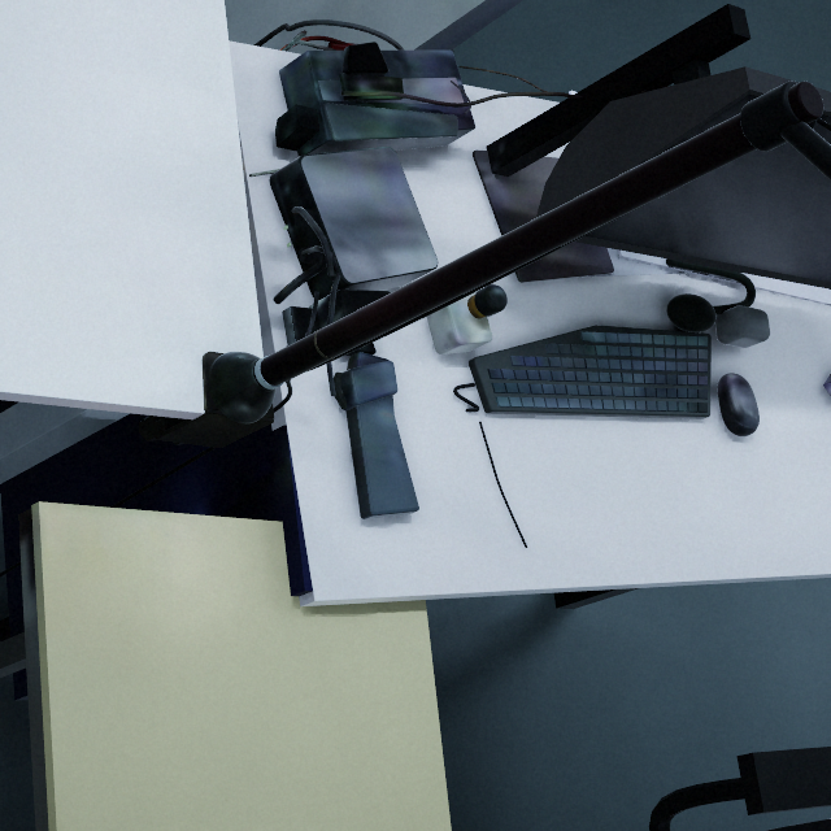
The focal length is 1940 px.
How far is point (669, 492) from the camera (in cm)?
227.9
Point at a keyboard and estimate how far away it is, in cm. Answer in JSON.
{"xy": [660, 365], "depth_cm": 231.5}
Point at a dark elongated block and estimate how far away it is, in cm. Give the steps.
Position in the image: (365, 379)
Edges: (359, 352), (388, 516)
Size in the image = √((388 - 359)² + (516 - 352)²) = 167 px
True size ≈ 17.4 cm
Distance = focal length · true size / size in the image = 1940 · 17.4 / 167 = 202.1 cm
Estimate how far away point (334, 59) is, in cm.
205.1
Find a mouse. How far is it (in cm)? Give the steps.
Position in the image: (735, 401)
Edges: (730, 372), (745, 436)
Size in the image = √((745 - 730)² + (436 - 372)²) = 66 px
True size ≈ 8.2 cm
Distance = focal length · true size / size in the image = 1940 · 8.2 / 66 = 241.0 cm
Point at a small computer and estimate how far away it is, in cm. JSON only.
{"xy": [369, 194], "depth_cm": 202.1}
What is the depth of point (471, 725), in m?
2.949
